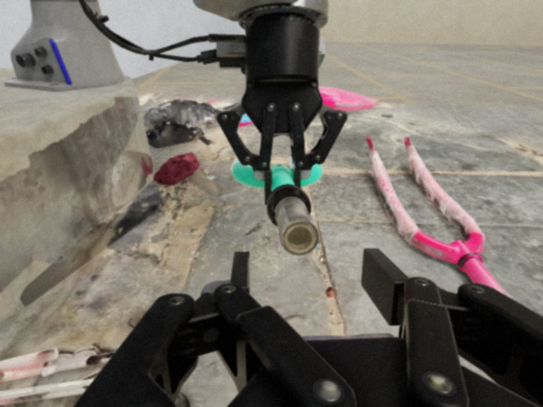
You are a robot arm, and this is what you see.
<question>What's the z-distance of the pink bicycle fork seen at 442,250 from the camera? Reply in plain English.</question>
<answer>About 45.7 cm from the camera.</answer>
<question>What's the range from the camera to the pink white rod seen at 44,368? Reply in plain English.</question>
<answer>31.5 cm, roughly.</answer>
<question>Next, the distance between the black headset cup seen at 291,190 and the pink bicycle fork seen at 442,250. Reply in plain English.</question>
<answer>Just about 32.3 cm.</answer>
